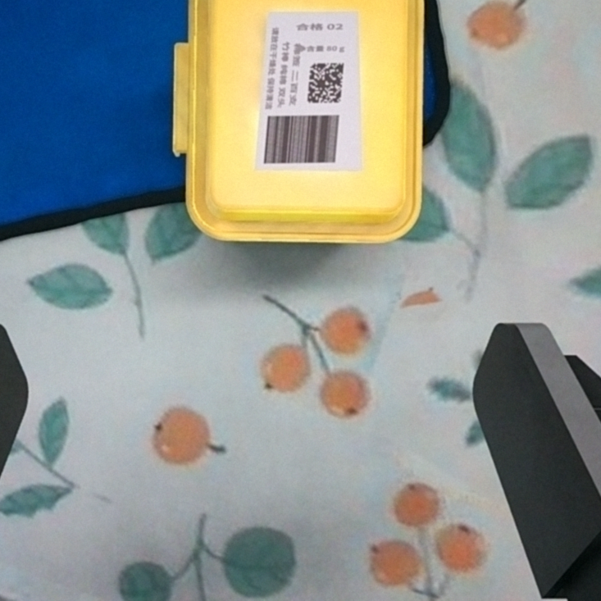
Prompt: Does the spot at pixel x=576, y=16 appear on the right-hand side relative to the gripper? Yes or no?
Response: Yes

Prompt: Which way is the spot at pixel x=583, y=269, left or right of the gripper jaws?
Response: right

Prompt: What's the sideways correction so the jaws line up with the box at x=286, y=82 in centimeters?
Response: right 1.0

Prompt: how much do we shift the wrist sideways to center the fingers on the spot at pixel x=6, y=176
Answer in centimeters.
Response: left 10.6

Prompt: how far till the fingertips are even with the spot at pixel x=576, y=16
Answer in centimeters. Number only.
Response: 19.1

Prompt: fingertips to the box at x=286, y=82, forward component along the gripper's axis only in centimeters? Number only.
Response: 9.1

